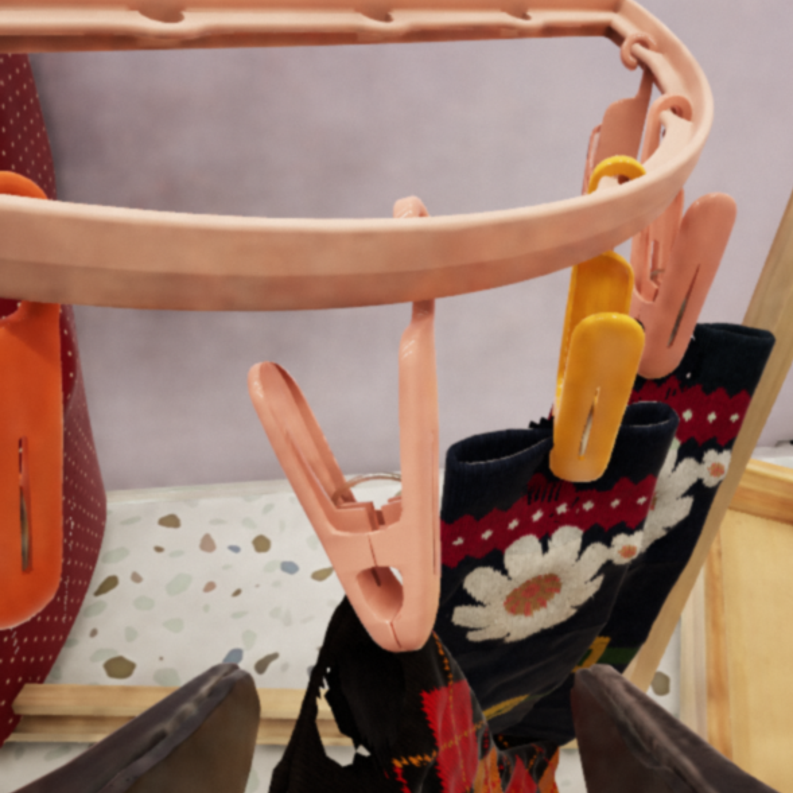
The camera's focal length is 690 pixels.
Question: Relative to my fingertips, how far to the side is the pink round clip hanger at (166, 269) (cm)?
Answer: 3.5cm to the left to line up with the pink round clip hanger at (166, 269).

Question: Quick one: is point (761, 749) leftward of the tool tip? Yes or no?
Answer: no

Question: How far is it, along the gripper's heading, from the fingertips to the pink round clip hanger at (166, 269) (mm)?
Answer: 26mm.

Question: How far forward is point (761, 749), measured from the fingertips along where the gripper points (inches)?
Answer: Roughly 6.1in.

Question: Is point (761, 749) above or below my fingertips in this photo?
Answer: Point (761, 749) appears below the fingertips in the photo.

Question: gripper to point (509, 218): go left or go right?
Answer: It's right for point (509, 218).

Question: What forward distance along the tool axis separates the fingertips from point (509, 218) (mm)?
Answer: 49mm.

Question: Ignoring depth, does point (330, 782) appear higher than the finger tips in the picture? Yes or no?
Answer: No.

